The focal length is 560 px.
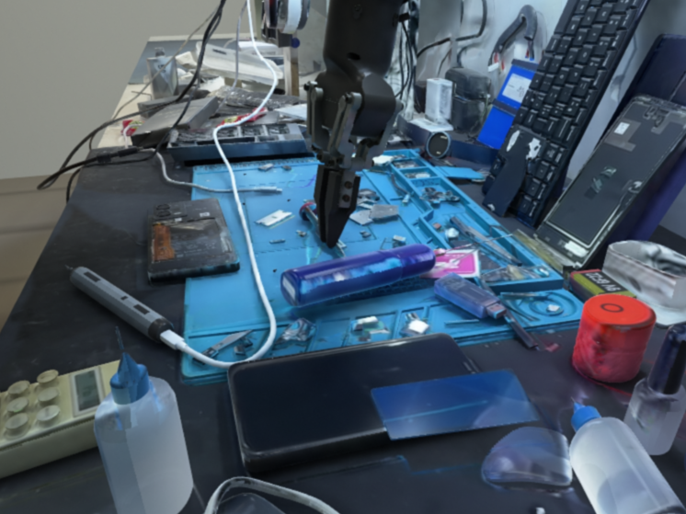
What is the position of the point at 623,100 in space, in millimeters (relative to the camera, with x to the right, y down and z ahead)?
(261, -145, 521)

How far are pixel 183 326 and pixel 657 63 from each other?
0.461 meters

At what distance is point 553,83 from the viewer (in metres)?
0.577

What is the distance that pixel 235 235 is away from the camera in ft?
1.824

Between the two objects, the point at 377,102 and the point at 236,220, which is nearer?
the point at 377,102

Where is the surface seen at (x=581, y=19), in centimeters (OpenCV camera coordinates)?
(23.6, -23.5, 55.6)

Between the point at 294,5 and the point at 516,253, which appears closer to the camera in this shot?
the point at 516,253

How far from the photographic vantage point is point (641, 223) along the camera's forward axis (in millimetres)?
486

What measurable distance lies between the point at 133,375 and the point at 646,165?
0.426 meters

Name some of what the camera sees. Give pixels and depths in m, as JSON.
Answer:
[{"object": "open black phone", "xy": [175, 252], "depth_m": 0.505}, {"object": "black keyboard", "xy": [553, 98], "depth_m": 0.570}, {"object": "blue film sheet", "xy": [426, 415], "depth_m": 0.309}, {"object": "black phone panel", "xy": [638, 131], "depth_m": 0.485}]

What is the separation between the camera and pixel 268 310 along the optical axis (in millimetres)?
418

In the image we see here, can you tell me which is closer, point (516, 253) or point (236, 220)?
point (516, 253)

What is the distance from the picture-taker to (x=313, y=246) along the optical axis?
531mm

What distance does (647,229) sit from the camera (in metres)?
0.480

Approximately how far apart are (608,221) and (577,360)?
16.5cm

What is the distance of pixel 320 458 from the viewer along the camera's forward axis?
30.0cm

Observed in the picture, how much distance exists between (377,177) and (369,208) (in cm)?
11.2

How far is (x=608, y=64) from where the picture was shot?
509 mm
